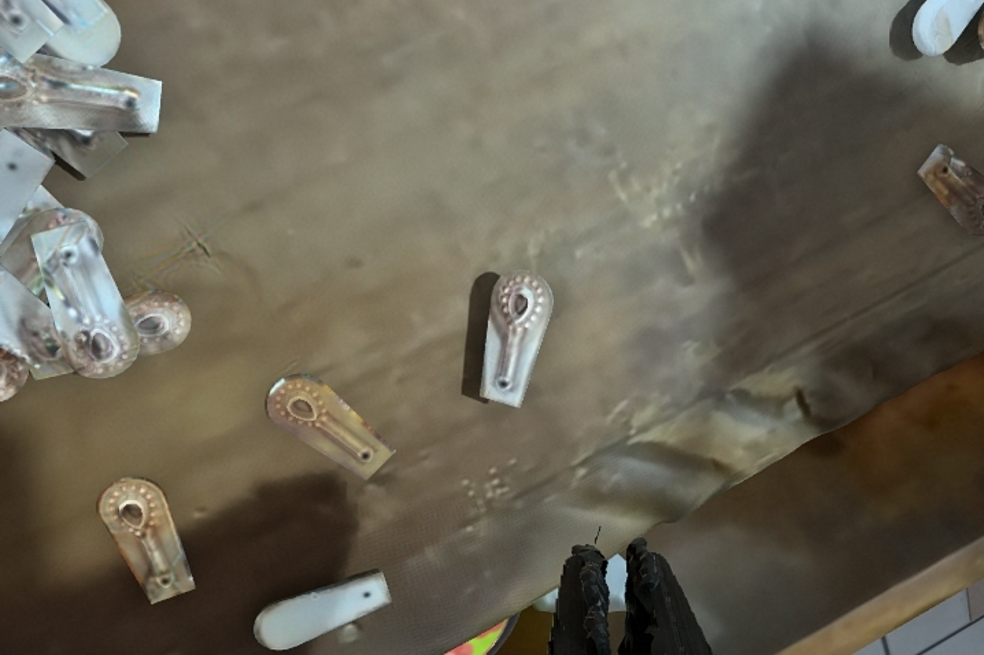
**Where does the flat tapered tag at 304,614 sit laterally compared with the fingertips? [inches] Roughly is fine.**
Maybe 2 inches to the left.

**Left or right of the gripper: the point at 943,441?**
From what I can see, right.

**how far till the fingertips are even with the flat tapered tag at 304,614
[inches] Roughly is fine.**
Roughly 1 inch.

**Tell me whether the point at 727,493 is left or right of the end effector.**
Pretty sure it's right.

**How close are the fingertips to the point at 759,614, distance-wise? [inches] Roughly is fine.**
Approximately 9 inches.

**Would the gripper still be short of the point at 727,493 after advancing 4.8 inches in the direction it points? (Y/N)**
Y.

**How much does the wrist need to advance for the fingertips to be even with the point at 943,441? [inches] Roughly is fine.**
Approx. 7 inches.

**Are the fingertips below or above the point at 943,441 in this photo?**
The fingertips appear below the point at 943,441 in the photo.

